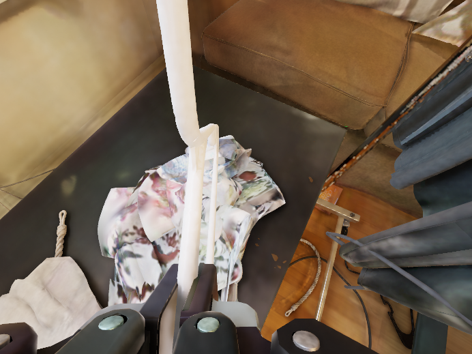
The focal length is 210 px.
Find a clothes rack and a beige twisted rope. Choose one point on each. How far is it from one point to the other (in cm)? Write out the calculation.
Clothes rack: pixel (454, 68), depth ≈ 27.3 cm
Beige twisted rope: pixel (61, 234), depth ≈ 41.5 cm
Gap across the image ≈ 68.0 cm
Depth gap = 41.5 - 27.3 = 14.2 cm
Total distance = sqrt(gap across the image^2 + depth gap^2) = sqrt(68.0^2 + 14.2^2) = 69.5 cm
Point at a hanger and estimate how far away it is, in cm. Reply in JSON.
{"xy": [406, 340], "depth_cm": 68.9}
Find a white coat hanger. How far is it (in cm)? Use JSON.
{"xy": [173, 50], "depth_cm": 5.0}
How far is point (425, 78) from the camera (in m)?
0.586
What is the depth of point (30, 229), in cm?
43.4
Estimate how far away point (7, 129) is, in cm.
70.5
